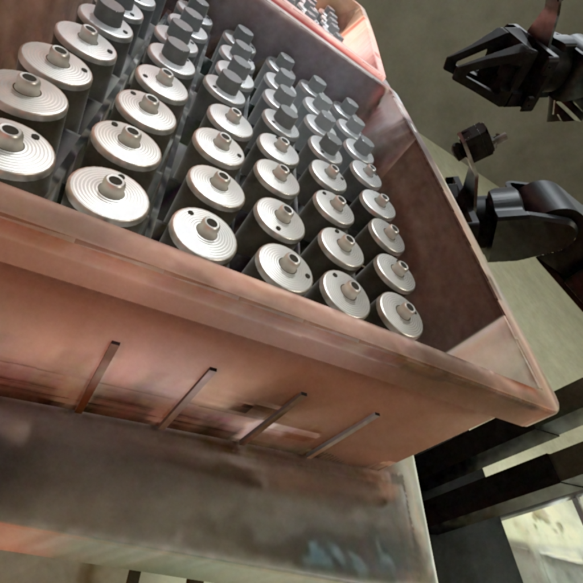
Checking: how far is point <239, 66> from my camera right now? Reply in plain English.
Point <239, 66> has a depth from the camera of 32.7 cm.
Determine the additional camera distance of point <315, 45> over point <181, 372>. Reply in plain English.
Point <315, 45> is farther from the camera than point <181, 372> by 24.1 cm.
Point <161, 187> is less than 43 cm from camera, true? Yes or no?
yes
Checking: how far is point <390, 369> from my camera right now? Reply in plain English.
The scene depth at point <390, 369> is 16.2 cm.
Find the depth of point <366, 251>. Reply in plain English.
From the viewpoint of this photo, point <366, 251> is 30.7 cm away.
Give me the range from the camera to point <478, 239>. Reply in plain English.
Seen from the camera, point <478, 239> lies at a depth of 43.6 cm.
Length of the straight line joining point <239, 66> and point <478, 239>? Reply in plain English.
Straight-line distance, point <239, 66> to point <478, 239>: 28.7 cm.
